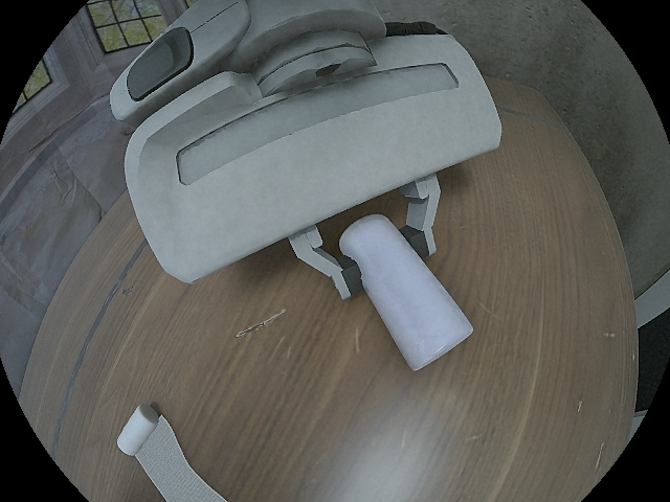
Q1. What distance is there between the white bandage at (148, 434) and the pale cylinder at (378, 242), in cm?
A1. 19.8 cm.

Q2. What's the depth to the white bandage at (148, 434), in cm?
A2. 9.4 cm.

Q3. quick q: the point at (140, 151) under 20 cm from the cam? True or false?
A3. True.

Q4. Now find how far the point at (338, 383) is from the point at (395, 162). [cm]
A4. 11.1 cm.

Q5. Need the closer of the point at (505, 213) and the pale cylinder at (378, 242) to the camera.
A5. The pale cylinder at (378, 242).

Q6. Determine the distance from the point at (123, 336) to the point at (140, 151). [cm]
A6. 18.7 cm.

